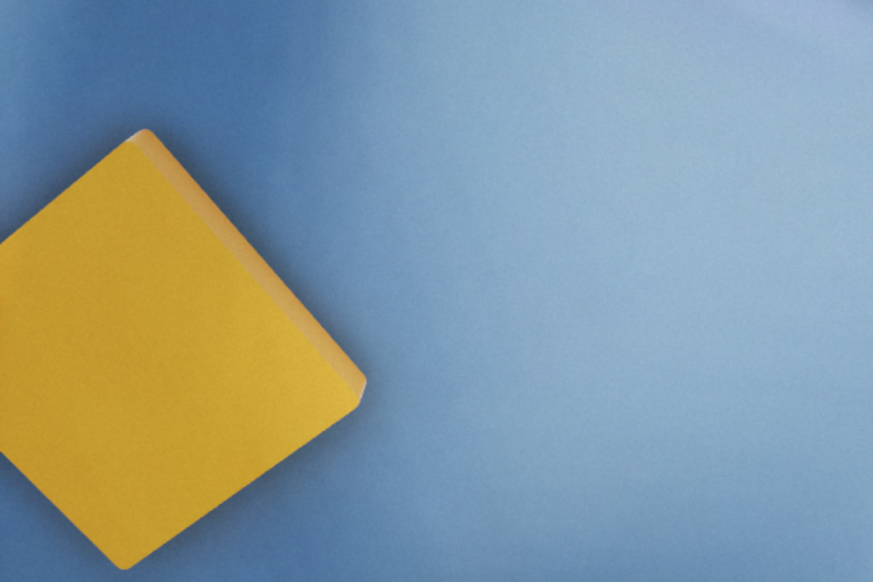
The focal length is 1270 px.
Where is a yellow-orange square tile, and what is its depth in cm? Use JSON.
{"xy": [135, 251], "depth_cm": 9.0}
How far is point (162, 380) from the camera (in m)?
0.094
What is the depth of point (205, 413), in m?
0.095
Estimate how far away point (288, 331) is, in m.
0.092
